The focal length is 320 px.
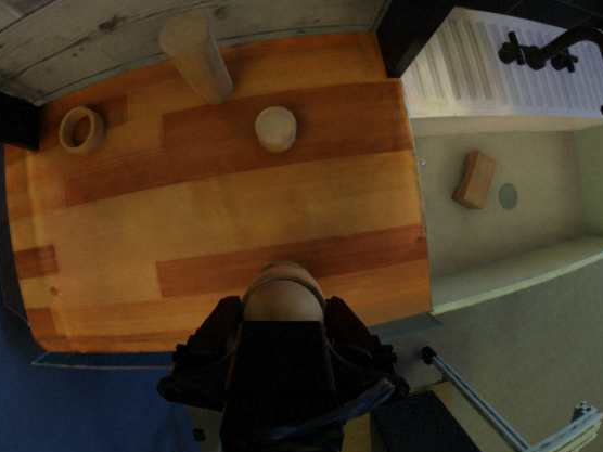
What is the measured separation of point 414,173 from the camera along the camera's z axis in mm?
248

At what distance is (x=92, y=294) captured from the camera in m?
0.24

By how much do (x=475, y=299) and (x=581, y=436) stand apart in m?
0.25

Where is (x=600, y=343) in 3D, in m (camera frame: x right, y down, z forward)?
(1.275, 0.492, 0.879)

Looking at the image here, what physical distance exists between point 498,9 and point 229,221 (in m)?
0.34

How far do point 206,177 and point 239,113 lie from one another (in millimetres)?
57

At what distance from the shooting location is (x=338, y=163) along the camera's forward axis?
0.24 metres

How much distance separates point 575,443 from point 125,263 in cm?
52.0

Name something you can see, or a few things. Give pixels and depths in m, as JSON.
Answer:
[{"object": "wooden bridge block", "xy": [477, 189], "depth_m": 0.316}, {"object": "wooden ring", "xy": [97, 136], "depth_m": 0.223}, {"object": "tall wooden cylinder", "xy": [189, 30], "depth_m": 0.146}, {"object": "short wooden cylinder", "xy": [276, 134], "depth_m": 0.212}]

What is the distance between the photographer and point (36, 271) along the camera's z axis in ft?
0.77

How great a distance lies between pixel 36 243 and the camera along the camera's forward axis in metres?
0.23

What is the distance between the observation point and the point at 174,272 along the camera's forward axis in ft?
0.80

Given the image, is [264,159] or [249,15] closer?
[249,15]

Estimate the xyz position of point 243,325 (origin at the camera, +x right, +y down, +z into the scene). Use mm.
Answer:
(-19, 33, 101)

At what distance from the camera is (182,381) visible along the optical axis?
0.11 m

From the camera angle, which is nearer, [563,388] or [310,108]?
[310,108]

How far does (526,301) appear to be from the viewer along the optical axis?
83.7 cm
